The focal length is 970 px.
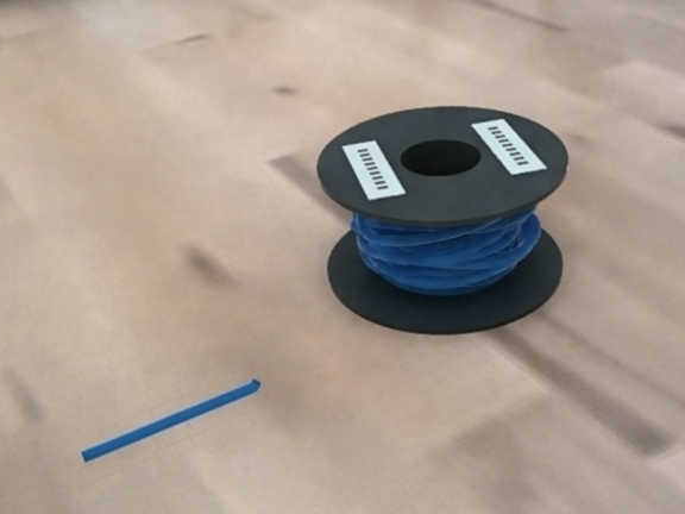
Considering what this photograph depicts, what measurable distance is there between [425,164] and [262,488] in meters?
0.11

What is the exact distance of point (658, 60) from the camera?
41.7 cm

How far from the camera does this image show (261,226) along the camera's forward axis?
325 mm

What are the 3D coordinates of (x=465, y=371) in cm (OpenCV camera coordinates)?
(3.2, 3.0, 25.4)

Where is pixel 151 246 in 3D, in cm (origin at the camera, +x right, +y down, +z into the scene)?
(-6.3, -0.3, 32.0)

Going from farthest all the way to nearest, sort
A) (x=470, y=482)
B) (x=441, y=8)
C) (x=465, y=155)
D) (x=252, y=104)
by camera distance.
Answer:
(x=441, y=8), (x=252, y=104), (x=465, y=155), (x=470, y=482)

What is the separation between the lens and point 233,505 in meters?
0.22

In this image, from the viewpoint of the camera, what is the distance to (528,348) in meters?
0.26

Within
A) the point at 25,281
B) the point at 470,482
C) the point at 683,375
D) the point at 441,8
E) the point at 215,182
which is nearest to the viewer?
the point at 470,482

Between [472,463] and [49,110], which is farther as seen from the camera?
[49,110]

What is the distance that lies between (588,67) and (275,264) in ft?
0.62

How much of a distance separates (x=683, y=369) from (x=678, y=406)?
0.048 feet

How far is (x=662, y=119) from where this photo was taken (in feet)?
1.21

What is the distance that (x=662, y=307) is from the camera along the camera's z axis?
270 mm

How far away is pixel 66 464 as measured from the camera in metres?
0.24

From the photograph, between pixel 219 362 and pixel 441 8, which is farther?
pixel 441 8

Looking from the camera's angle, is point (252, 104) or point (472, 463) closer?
point (472, 463)

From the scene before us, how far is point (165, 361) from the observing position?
267 mm

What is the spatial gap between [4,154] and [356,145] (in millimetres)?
175

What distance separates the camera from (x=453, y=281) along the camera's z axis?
0.883ft

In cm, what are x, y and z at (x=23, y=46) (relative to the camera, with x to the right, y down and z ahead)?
(-16.6, -10.9, 50.0)

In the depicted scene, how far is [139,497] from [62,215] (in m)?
0.15

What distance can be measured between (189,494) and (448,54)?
0.28 metres
